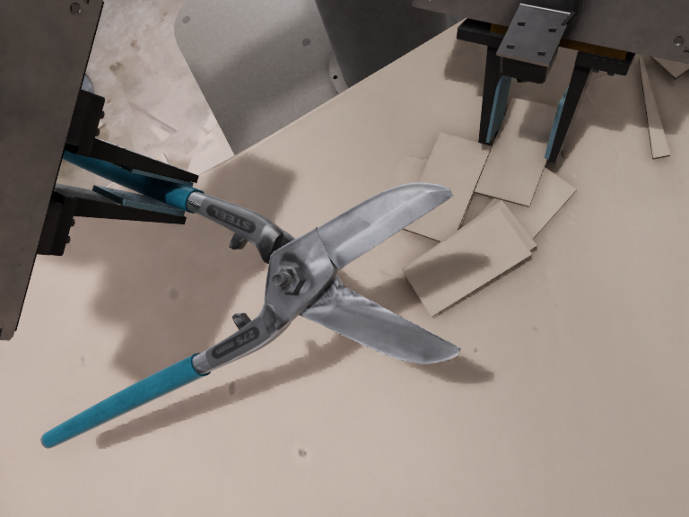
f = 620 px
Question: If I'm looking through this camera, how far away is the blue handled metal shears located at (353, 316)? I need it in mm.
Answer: 291

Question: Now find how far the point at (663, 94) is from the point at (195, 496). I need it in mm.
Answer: 389

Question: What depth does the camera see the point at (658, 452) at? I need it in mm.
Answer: 339

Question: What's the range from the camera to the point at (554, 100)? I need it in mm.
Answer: 413

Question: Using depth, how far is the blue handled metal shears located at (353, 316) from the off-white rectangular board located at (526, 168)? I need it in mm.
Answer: 176

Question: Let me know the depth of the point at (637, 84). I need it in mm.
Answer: 401

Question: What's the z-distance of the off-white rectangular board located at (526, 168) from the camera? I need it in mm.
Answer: 398

